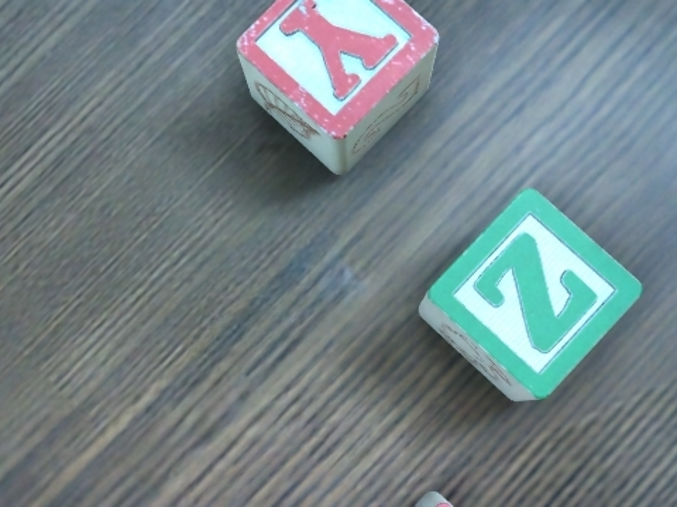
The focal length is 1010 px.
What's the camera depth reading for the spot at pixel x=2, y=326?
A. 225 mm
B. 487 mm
A
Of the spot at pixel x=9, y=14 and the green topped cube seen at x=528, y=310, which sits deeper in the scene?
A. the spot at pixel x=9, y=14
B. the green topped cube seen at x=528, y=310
A
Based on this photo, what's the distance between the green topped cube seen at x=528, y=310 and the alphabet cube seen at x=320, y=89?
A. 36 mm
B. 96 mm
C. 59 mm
C
